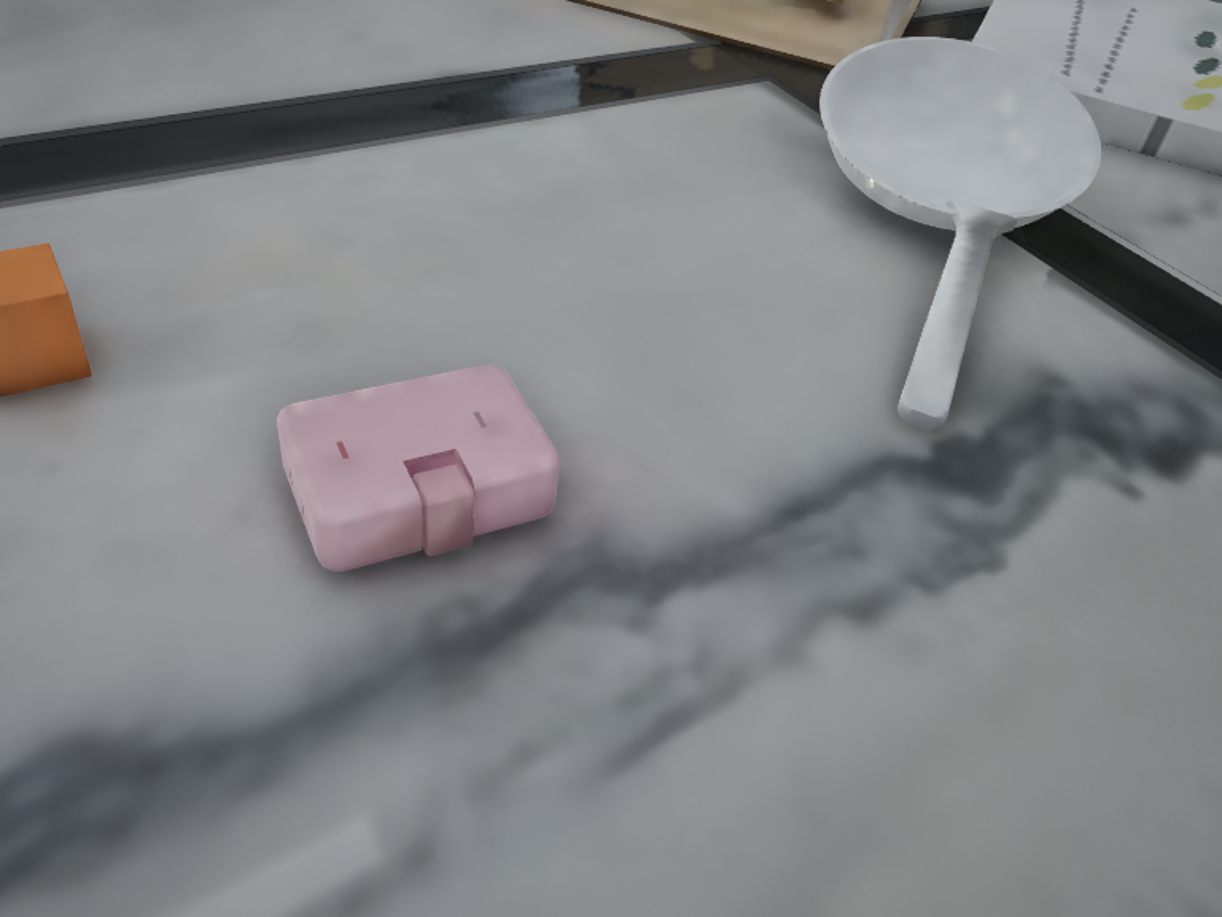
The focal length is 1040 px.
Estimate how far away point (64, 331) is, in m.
0.291
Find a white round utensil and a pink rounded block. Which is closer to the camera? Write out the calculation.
White round utensil: at (930, 159), depth ≈ 46.3 cm
Pink rounded block: at (435, 438), depth ≈ 27.0 cm
Depths: 27.0 < 46.3
Closer to the camera: pink rounded block
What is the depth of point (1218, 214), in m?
0.471
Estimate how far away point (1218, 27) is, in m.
0.607
